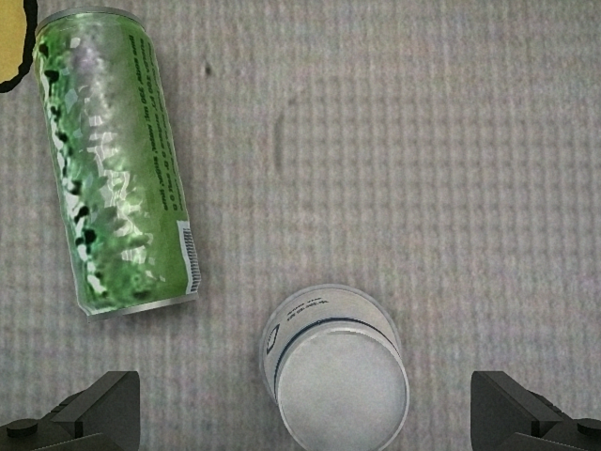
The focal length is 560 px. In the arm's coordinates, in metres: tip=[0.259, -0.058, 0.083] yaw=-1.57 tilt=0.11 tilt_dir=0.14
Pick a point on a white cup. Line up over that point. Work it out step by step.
White cup: at (311, 372)
Where the gripper would land: (306, 360)
Gap right in the image ≈ 0.001 m
Gap up in the image ≈ -0.004 m
Image right, in the arm's axes = (cos(yaw), sin(yaw)) = (cos(-1.57), sin(-1.57)) = (0.001, -1.000)
Image up, in the arm's axes = (-sin(yaw), cos(yaw)) = (1.000, 0.001)
Move = gap right × image right + gap up × image up = 0.001 × (0.001, -1.000) + (-0.004) × (1.000, 0.001) = (-0.004, -0.001) m
Goal = tip + move = (0.259, -0.058) + (-0.004, -0.001) = (0.255, -0.059) m
Length of the move = √((-0.004)² + (-0.001)²) = 0.004 m
Already lined up (within 0.02 m)? 0.004 < 0.02, so yes
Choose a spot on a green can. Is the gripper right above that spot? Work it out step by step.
Green can: at (100, 170)
Where the gripper would land: (306, 360)
Gap right in the image ≈ -0.090 m
Gap up in the image ≈ 0.078 m
Image right, in the arm's axes = (cos(yaw), sin(yaw)) = (cos(-1.57), sin(-1.57)) = (0.001, -1.000)
Image up, in the arm's axes = (-sin(yaw), cos(yaw)) = (1.000, 0.001)
Move = gap right × image right + gap up × image up = -0.090 × (0.001, -1.000) + 0.078 × (1.000, 0.001) = (0.078, 0.090) m
Goal = tip + move = (0.259, -0.058) + (0.078, 0.090) = (0.337, 0.032) m
Length of the move = √(0.078² + 0.090²) = 0.119 m
Lined up (within 0.02 m)? 0.119 ≥ 0.02, so no
